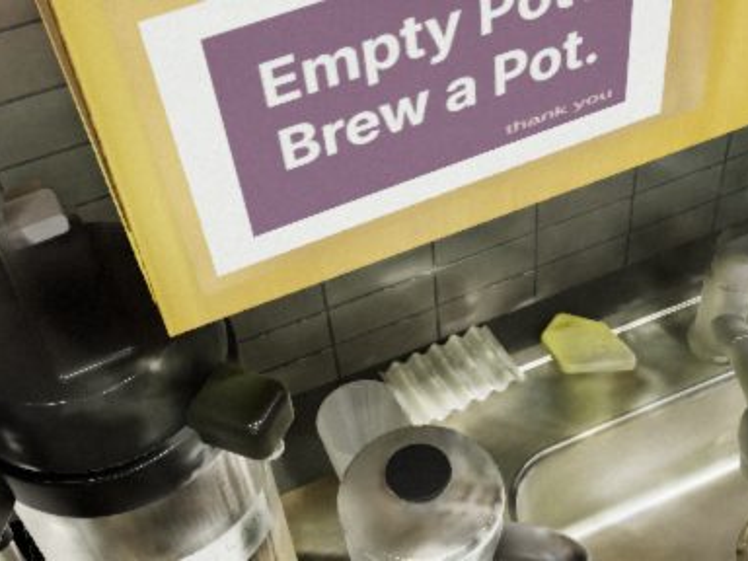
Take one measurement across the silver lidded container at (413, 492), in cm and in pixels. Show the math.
True size ≈ 10.0 cm
Opposite edges: (339, 492), (502, 492)
Apparent size = 502 - 339 = 163 px
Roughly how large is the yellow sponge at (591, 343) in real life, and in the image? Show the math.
True size ≈ 7.2 cm
Opposite edges: (542, 343), (623, 343)
Apparent size = 623 - 542 = 81 px
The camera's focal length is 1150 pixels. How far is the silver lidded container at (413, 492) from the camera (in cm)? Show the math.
Distance from the camera = focal length · true size / apparent size = 1150 · 10.0 / 163 = 70.6 cm
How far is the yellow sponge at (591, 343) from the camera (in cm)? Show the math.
Distance from the camera = focal length · true size / apparent size = 1150 · 7.2 / 81 = 102.2 cm
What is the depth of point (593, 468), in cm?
101.5
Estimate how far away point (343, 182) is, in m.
0.440
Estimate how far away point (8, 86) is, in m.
0.692
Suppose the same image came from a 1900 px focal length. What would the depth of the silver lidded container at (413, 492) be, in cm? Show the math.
Distance from the camera = focal length · true size / apparent size = 1900 · 10.0 / 163 = 116.6 cm
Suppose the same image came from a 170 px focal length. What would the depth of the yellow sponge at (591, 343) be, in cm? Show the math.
Distance from the camera = focal length · true size / apparent size = 170 · 7.2 / 81 = 15.1 cm
